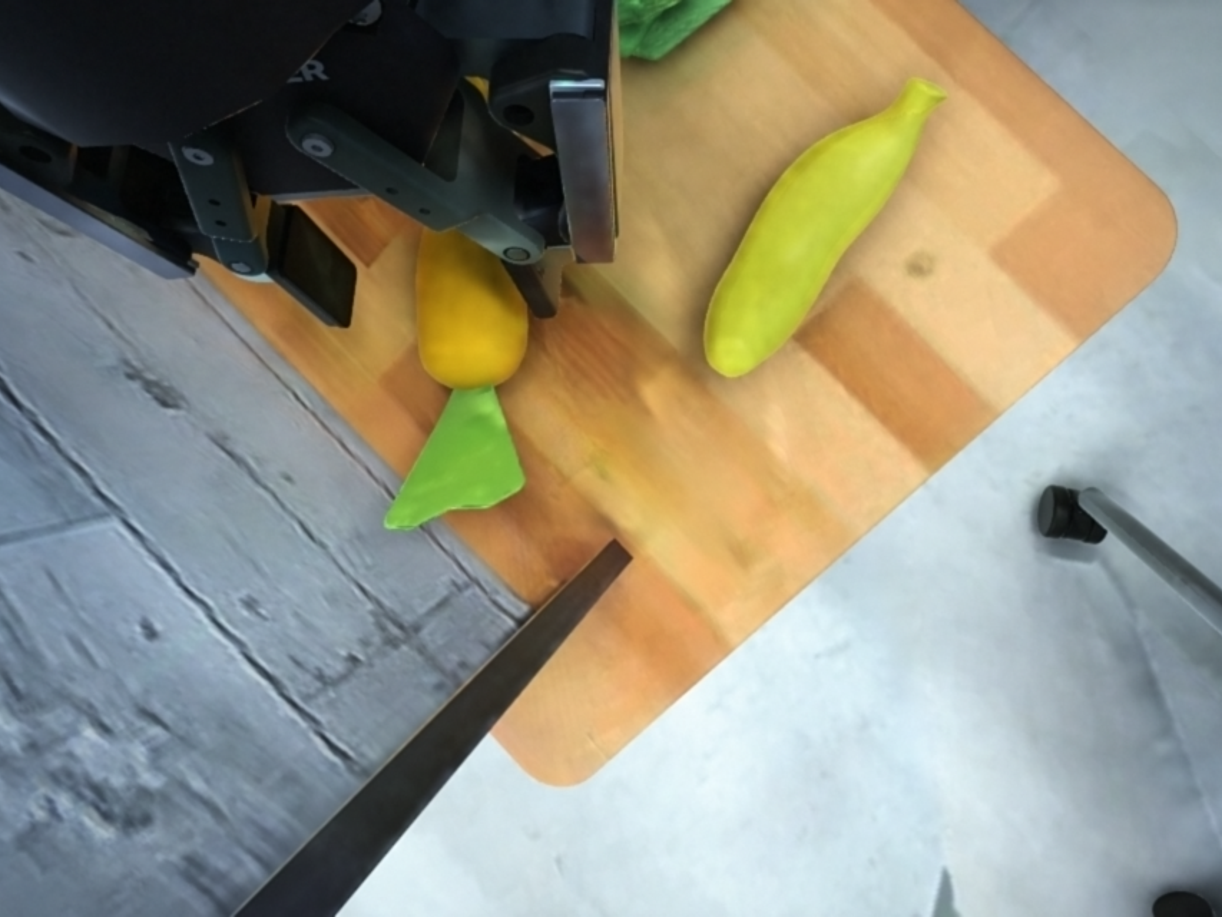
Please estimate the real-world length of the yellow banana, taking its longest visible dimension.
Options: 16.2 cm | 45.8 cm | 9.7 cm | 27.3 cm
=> 9.7 cm
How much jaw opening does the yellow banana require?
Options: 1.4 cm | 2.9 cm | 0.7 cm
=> 2.9 cm
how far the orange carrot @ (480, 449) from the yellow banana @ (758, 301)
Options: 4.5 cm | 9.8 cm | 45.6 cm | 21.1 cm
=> 9.8 cm
